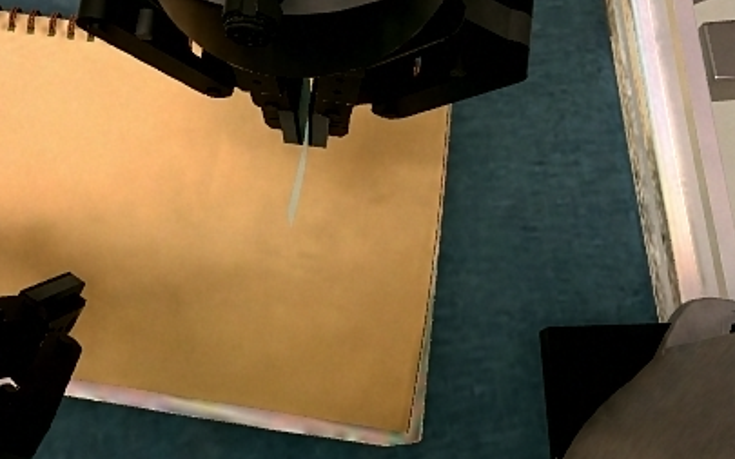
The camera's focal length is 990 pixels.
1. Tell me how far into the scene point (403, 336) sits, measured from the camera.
38.2 cm
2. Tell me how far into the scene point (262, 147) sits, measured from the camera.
39.6 cm
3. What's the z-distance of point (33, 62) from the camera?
40.0 cm
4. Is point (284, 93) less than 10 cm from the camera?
nope
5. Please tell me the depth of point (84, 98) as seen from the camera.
39.7 cm
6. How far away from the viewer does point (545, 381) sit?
38.6 cm
